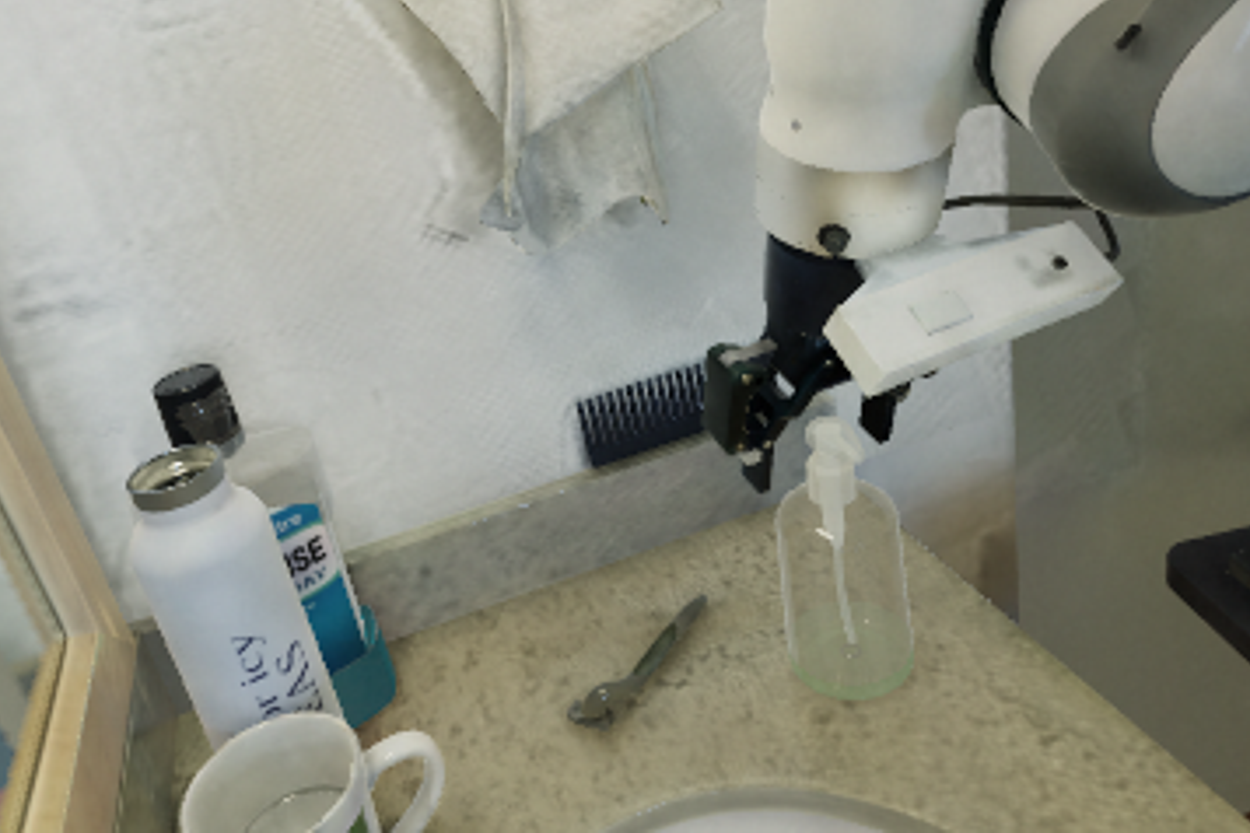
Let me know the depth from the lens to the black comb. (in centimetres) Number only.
79

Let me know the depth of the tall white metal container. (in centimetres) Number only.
53

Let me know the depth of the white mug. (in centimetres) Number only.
55

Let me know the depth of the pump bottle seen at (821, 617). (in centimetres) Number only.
60

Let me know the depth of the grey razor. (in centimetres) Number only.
64

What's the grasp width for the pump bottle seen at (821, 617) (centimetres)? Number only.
7

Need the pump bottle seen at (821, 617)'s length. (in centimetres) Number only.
18

